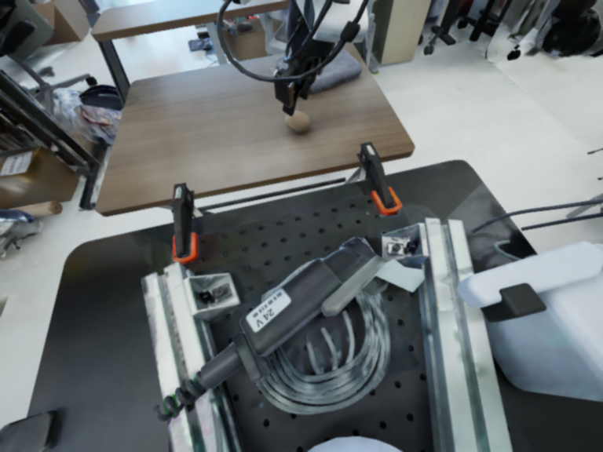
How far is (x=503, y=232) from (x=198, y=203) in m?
1.324

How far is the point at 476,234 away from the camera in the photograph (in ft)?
1.023

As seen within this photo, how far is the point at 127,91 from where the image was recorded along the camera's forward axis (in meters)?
0.664

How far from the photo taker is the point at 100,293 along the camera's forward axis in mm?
303

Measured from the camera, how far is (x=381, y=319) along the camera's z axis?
23.9 cm

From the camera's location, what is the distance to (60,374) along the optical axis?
26.2 cm

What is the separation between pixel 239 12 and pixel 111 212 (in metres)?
0.518

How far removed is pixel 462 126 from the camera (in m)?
1.491

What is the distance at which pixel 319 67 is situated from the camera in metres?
0.240

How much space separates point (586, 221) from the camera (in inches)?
44.43

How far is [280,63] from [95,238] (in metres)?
1.304

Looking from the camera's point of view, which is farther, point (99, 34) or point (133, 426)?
point (99, 34)

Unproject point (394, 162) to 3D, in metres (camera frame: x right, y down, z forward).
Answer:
(0.532, -0.361, 1.385)

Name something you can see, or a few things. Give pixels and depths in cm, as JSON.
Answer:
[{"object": "black electrical equipment", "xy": [345, 265], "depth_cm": 23.5}]

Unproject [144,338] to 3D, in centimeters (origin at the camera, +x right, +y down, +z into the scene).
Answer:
(-17.9, 12.8, 27.5)

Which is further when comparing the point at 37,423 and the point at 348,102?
the point at 348,102

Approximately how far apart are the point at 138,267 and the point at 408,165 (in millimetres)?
1387

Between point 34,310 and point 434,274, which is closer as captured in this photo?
point 434,274
